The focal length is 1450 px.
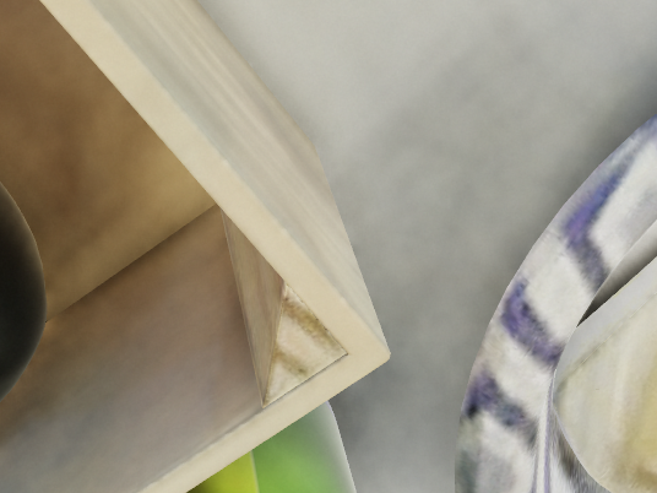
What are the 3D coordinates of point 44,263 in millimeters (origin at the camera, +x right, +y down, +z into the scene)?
(-47, 3, 237)

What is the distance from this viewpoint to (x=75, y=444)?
0.208 metres

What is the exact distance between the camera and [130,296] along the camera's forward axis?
0.759 ft

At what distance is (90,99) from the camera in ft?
0.735

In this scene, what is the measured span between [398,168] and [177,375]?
0.194 ft

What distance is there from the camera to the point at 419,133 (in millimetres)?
241

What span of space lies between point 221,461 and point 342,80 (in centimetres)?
7.2

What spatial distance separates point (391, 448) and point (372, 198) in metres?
0.053

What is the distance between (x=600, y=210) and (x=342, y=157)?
49 millimetres

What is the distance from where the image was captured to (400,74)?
0.235 m

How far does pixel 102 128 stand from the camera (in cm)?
22.7

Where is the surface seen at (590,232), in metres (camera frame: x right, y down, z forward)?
(0.037, -0.002, 0.211)

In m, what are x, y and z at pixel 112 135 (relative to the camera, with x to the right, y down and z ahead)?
(-0.034, -0.018, 0.228)

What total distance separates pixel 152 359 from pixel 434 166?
2.42 inches

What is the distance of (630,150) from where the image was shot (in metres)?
0.208

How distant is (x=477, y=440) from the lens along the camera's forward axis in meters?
0.227

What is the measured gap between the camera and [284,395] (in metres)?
0.187

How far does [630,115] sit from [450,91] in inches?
1.25
